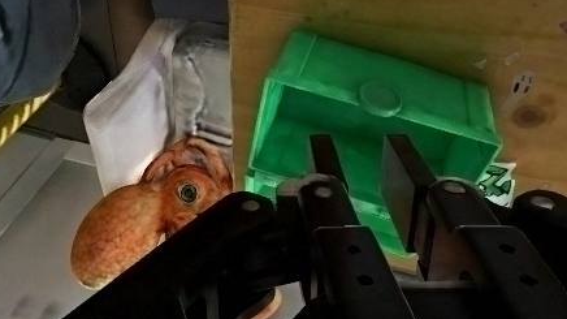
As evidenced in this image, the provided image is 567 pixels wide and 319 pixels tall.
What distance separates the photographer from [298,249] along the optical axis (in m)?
0.122

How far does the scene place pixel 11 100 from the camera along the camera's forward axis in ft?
1.744

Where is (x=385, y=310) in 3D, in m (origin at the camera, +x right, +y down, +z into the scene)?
(0.016, 0.024, 0.080)

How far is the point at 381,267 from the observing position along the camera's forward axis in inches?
3.52

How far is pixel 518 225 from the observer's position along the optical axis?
0.121 m

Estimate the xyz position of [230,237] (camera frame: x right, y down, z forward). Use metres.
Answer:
(-0.011, 0.017, 0.105)

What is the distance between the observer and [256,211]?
0.373 ft

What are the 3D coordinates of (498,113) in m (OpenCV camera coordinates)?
(0.141, -0.030, 0.340)

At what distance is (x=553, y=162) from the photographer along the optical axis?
355 millimetres

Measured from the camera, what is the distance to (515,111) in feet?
1.100

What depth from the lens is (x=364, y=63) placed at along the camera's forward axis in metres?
0.320

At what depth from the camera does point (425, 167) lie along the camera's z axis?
0.142 meters
